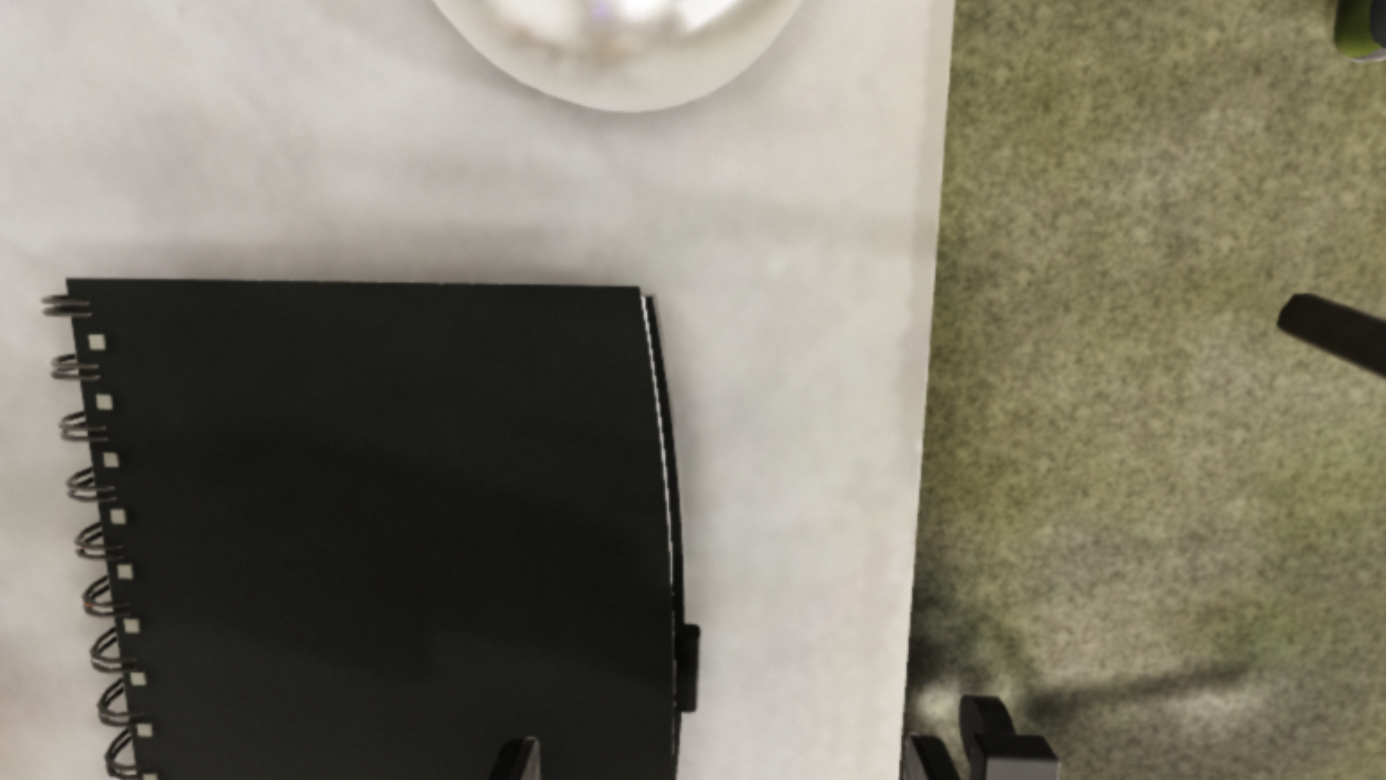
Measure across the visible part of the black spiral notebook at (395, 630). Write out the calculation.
True size: about 14.2 cm
Edges: (112, 626), (701, 635)
Size in the image = sqrt((701 - 112)^2 + (635 - 626)^2) = 589 px
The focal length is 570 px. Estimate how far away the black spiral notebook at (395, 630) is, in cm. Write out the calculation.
Depth = focal length * true size / size in the image = 570 * 14.2 / 589 = 13.7 cm
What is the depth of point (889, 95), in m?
0.140
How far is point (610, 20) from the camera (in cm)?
9.6
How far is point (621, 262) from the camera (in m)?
0.147
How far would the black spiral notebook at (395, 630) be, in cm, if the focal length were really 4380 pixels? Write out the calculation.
Depth = focal length * true size / size in the image = 4380 * 14.2 / 589 = 105.6 cm
